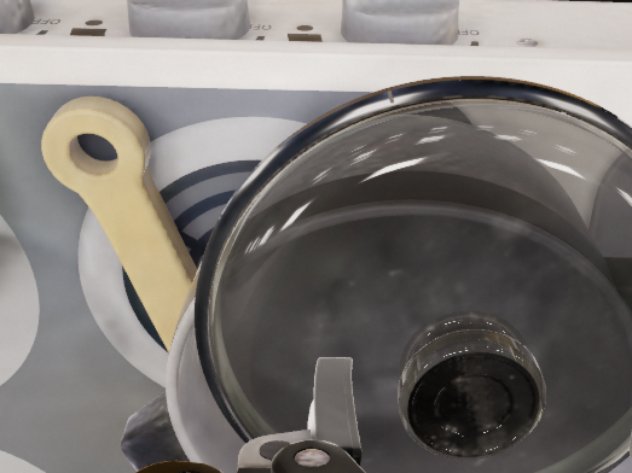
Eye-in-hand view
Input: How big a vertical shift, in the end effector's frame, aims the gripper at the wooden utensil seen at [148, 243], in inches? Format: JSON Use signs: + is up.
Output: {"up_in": 0.4}
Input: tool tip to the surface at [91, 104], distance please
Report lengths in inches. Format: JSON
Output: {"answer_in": 5.3}
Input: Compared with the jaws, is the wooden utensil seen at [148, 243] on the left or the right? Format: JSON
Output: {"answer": "left"}
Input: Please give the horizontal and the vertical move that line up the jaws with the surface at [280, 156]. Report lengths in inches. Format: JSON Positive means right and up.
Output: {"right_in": -1.7, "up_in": 1.9}
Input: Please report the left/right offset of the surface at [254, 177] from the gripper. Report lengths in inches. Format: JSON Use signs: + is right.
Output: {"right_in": -1.9}
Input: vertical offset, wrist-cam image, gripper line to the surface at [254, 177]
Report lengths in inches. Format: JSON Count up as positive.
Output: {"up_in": 1.7}
